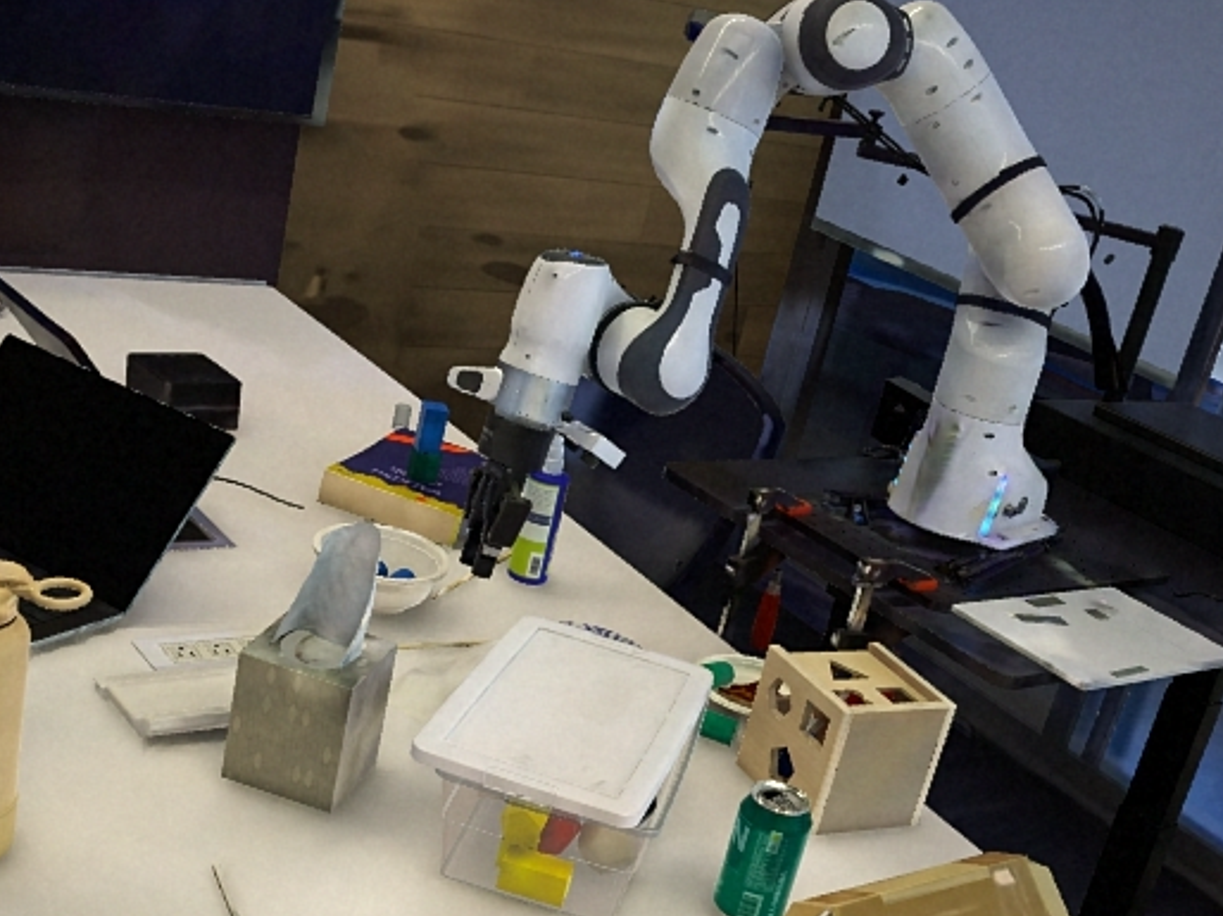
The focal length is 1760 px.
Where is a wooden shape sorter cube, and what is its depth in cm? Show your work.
Location: (891, 776)
Opposite edges: (749, 711), (937, 765)
Apparent span = sqrt((937 - 749)^2 + (765 - 711)^2) = 196 px
Actual span: about 19.6 cm
Distance from the camera = focal length * actual span / apparent span = 1760 * 19.6 / 196 = 176.0 cm
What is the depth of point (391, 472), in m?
2.26
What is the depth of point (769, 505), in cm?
208.0
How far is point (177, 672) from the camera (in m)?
1.74
